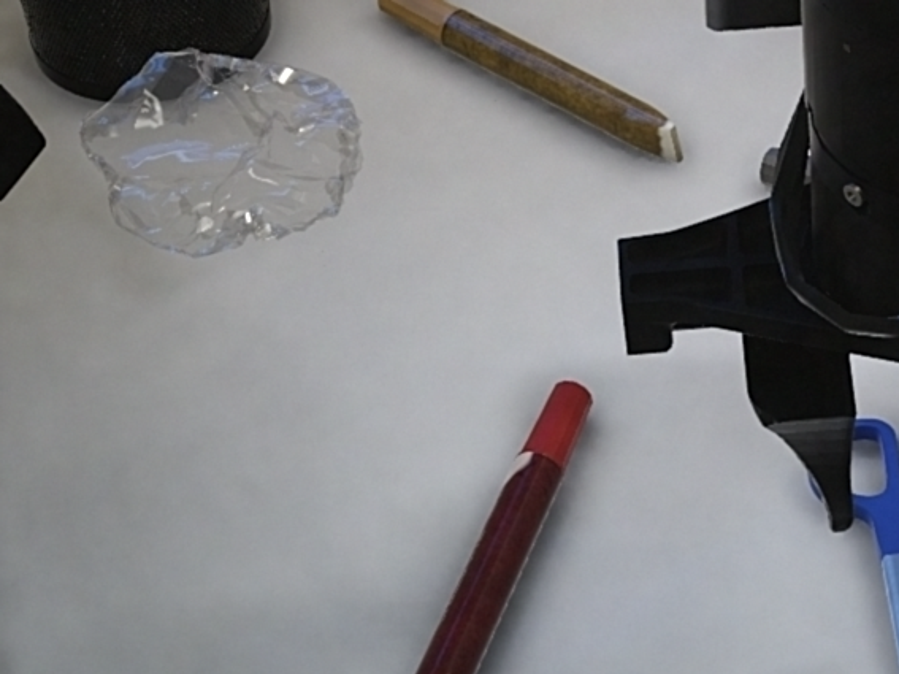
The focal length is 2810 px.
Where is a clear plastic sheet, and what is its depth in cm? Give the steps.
Position in the image: (198, 137)
Opposite edges: (99, 172), (356, 116)
Span in pixels = sqrt((356 - 99)**2 + (172 - 116)**2) = 263 px
Physical span ~ 8.2 cm
Distance from the camera = focal length * physical span / span in pixels = 2810 * 8.2 / 263 = 87.6 cm
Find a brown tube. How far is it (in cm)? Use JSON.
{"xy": [463, 34], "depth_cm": 92.2}
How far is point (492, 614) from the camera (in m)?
0.744
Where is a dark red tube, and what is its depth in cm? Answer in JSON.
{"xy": [459, 624], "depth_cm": 73.6}
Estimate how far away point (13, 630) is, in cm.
75.7
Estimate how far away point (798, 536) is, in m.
0.777
